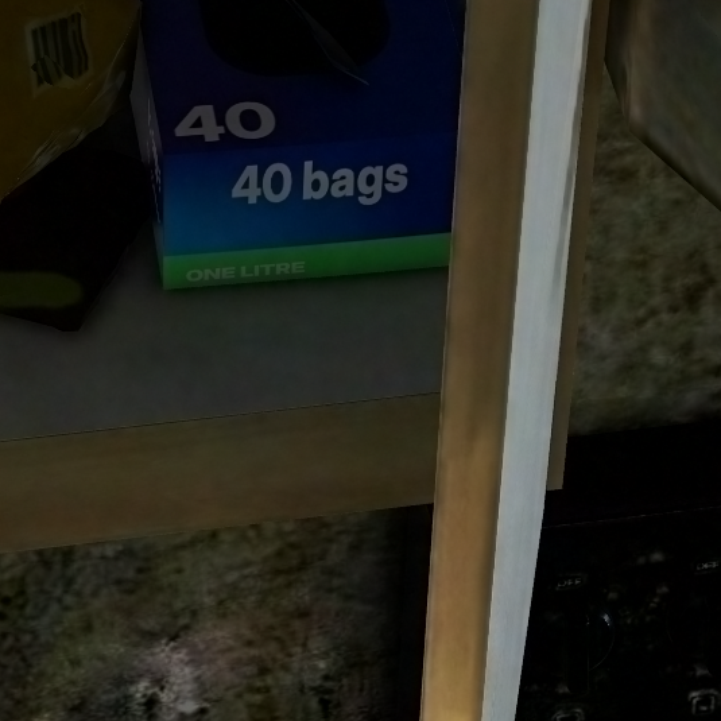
(1) From the viewpoint of this shot, is point [206, 237] under 0.9 m away?
[1] No [2] Yes
Solution: [1]
(2) What distance separates point [201, 581] from the camera?
[1] 2.22 m [2] 3.21 m
Solution: [1]
(3) the depth at point [279, 225]?
[1] 0.88 m [2] 0.44 m [3] 0.22 m [4] 1.77 m
Solution: [4]
(4) which of point [144, 90] and point [516, 169] does the camera see from farther away
[1] point [144, 90] [2] point [516, 169]
Solution: [1]
(5) Point [380, 217] is how far from the camera?
[1] 3.52 m [2] 1.78 m [3] 0.90 m
Solution: [2]
(6) What's the 3D distance point [279, 225] to point [380, 217]?
[1] 0.04 m [2] 0.07 m [3] 0.03 m
Solution: [1]
(7) camera to point [263, 243] distance pls
[1] 1.10 m [2] 1.78 m
Solution: [2]
(8) Report the point-to-point distance between point [263, 243] and point [144, 90].
[1] 0.09 m [2] 0.04 m
Solution: [1]
